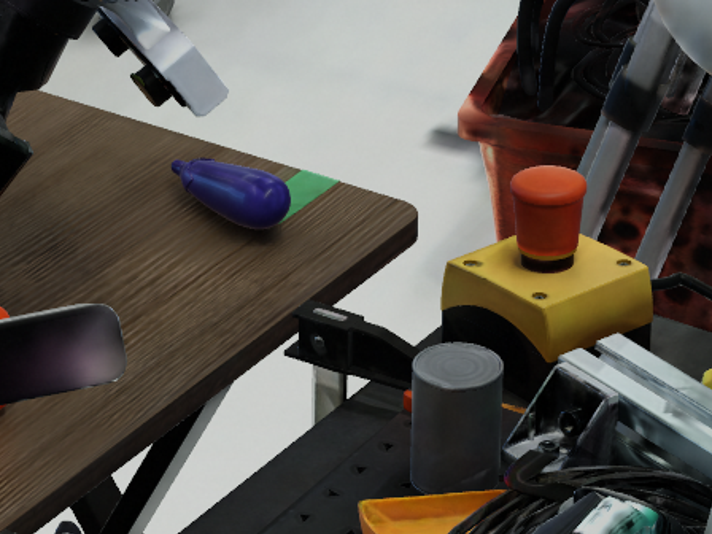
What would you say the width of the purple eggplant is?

0.03m

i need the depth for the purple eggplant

2.34m

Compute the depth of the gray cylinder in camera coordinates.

2.08m

